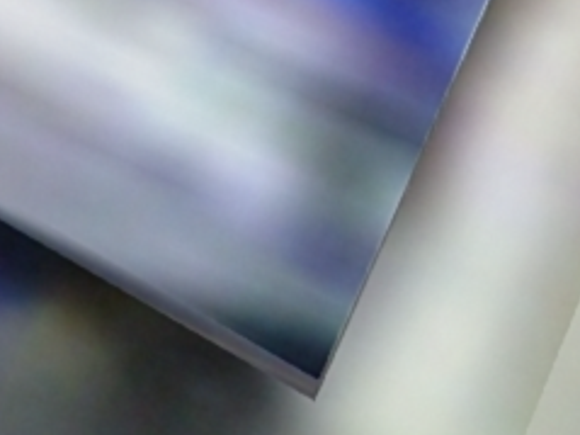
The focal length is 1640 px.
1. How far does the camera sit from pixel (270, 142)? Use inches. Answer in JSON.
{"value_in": 7.6}
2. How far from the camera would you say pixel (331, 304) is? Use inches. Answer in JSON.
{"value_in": 7.4}
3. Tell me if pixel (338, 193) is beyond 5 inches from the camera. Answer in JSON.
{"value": true}
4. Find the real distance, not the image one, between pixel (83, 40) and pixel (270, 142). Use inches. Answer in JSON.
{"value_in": 1.0}
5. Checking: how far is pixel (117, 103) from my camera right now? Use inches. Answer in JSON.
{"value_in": 7.6}
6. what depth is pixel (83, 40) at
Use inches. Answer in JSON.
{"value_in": 7.7}
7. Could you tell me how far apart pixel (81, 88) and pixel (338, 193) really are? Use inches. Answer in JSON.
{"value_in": 1.3}
